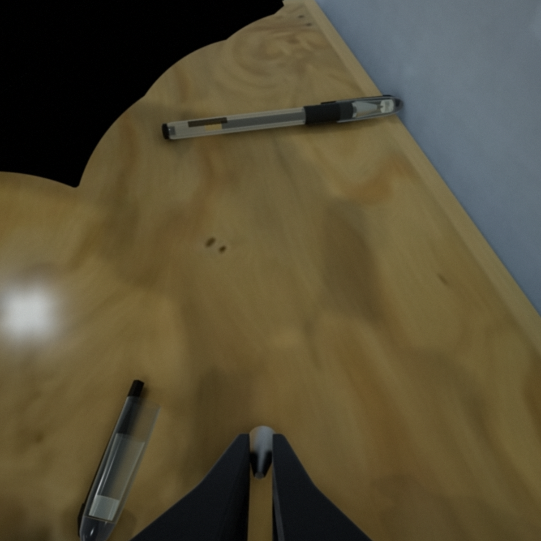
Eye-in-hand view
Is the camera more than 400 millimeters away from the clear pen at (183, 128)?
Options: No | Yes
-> No
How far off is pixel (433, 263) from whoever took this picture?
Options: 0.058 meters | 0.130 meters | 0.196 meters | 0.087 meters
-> 0.196 meters
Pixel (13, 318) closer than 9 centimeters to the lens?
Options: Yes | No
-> No
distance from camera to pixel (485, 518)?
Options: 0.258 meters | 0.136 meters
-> 0.136 meters
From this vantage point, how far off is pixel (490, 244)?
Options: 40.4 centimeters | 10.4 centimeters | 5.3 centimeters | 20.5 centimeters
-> 20.5 centimeters
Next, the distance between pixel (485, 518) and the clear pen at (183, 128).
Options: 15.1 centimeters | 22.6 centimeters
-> 22.6 centimeters
